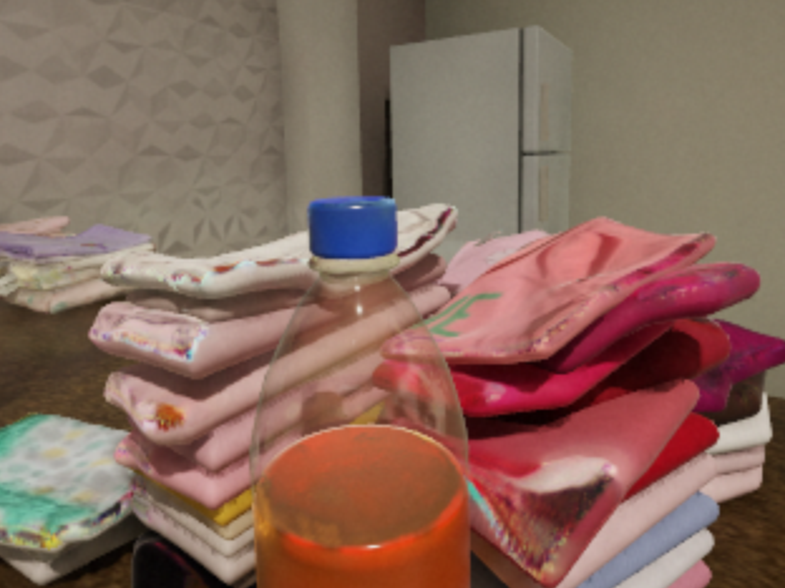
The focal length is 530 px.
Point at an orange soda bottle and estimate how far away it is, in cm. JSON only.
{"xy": [383, 586], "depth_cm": 16.5}
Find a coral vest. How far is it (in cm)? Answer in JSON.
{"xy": [559, 272], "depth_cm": 27.8}
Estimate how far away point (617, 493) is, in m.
0.176
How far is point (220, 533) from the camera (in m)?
0.257
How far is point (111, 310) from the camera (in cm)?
28.0
